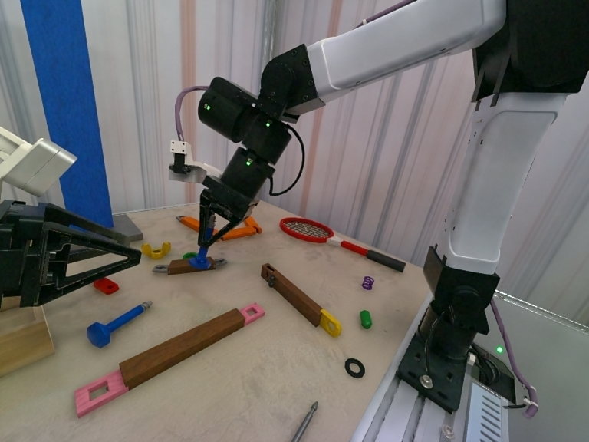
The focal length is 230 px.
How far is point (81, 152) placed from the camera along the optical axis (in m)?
0.439

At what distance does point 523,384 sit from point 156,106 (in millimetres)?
934

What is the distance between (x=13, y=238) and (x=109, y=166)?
20.65 inches

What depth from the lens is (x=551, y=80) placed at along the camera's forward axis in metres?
0.201

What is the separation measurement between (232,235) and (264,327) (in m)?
0.287

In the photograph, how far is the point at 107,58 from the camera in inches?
21.28

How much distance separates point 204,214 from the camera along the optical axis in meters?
0.328

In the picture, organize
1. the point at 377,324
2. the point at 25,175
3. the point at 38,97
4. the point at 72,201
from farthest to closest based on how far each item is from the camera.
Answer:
the point at 38,97, the point at 72,201, the point at 377,324, the point at 25,175

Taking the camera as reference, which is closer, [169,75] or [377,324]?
[377,324]

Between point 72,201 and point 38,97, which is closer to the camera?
point 72,201

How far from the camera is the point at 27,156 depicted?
174 mm

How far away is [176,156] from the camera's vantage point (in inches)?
12.16

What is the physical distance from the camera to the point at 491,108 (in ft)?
0.780

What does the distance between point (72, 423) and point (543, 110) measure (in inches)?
20.66

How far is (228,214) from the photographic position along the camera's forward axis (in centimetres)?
31.6

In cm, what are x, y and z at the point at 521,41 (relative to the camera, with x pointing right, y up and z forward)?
(19.6, 15.4, 19.9)

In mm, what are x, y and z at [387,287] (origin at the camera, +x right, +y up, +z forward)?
(198, -141, 490)

